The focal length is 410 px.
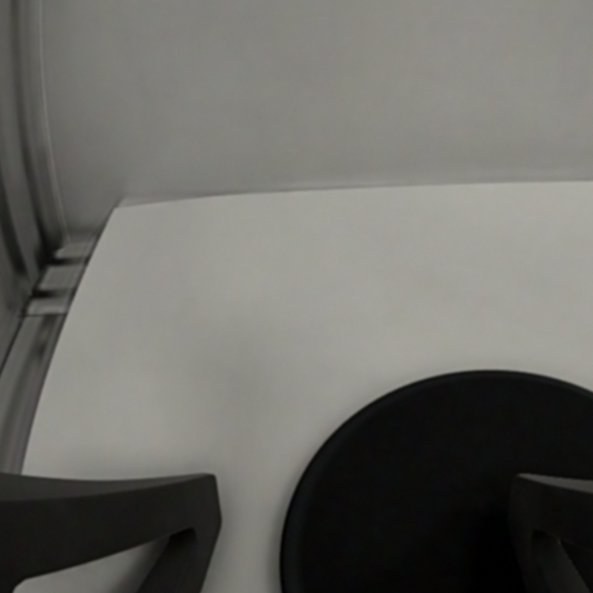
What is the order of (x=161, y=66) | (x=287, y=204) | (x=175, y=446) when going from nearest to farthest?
(x=175, y=446) < (x=161, y=66) < (x=287, y=204)

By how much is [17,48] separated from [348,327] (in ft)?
0.672

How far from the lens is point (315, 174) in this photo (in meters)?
0.241

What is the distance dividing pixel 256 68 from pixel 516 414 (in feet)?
0.653

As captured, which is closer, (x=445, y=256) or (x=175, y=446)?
(x=175, y=446)

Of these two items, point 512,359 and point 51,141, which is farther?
point 51,141

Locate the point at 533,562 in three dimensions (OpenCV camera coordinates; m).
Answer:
(0.041, 0.054, 0.059)

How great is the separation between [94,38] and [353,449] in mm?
211

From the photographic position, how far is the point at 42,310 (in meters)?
0.173

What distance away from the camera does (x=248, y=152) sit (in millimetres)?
223

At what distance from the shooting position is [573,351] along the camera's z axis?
126 millimetres

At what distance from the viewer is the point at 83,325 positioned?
14.1 cm

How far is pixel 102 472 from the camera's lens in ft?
0.316

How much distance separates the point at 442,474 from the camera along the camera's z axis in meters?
0.091

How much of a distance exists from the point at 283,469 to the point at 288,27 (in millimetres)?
203

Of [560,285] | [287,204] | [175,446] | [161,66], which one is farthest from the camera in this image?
[287,204]

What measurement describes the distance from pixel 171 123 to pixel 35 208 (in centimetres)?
9.1

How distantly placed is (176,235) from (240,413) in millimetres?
110

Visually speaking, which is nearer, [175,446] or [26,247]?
[175,446]

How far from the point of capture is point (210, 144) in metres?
0.214

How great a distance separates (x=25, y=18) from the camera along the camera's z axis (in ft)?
0.462

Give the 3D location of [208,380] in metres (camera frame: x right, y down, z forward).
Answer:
(-0.027, 0.026, 0.124)

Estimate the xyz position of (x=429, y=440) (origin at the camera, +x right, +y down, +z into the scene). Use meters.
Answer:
(0.033, 0.039, 0.100)
